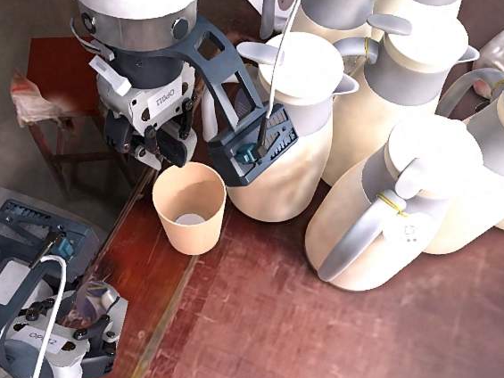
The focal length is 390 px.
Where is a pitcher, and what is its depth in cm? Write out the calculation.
Location: (375, 249)
Edges: (327, 193), (418, 255)
Apparent size = sqrt((418 - 327)**2 + (255 - 193)**2) = 110 px
Physical size ~ 12.9 cm
Depth = focal length * physical size / apparent size = 390 * 12.9 / 110 = 45.7 cm
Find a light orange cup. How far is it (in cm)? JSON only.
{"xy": [181, 193], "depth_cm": 56.6}
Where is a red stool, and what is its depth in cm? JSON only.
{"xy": [60, 89], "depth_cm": 102.5}
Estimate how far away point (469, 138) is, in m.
0.380
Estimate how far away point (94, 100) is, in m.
1.015
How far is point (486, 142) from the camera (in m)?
0.429
